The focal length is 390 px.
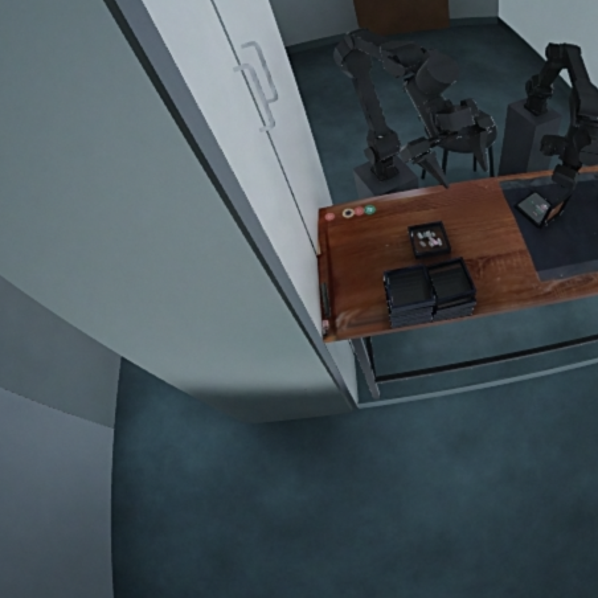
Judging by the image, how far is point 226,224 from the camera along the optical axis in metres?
0.52

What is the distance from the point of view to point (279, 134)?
0.73m

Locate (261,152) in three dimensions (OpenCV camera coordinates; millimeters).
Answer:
(-60, -231, 587)

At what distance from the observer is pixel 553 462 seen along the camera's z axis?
117.8 cm

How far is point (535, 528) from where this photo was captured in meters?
1.08

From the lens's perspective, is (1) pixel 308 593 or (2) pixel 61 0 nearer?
(2) pixel 61 0

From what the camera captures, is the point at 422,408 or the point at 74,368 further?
the point at 74,368

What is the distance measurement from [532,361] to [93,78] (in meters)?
1.65

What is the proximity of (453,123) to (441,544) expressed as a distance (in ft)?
4.45

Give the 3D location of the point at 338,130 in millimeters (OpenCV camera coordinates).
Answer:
(244, -1076, 2328)

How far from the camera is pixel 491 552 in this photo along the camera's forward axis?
3.595 feet

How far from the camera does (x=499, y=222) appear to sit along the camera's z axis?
893 millimetres

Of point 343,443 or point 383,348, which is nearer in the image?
point 343,443

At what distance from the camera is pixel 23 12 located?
0.741 ft

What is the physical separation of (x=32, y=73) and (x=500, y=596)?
1.80m

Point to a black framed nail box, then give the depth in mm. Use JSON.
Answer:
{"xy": [422, 237], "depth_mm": 918}

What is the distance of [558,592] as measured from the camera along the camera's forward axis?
0.93 metres

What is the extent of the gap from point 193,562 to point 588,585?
161.0cm

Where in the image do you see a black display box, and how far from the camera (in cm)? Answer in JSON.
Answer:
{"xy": [536, 199], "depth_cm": 88.3}
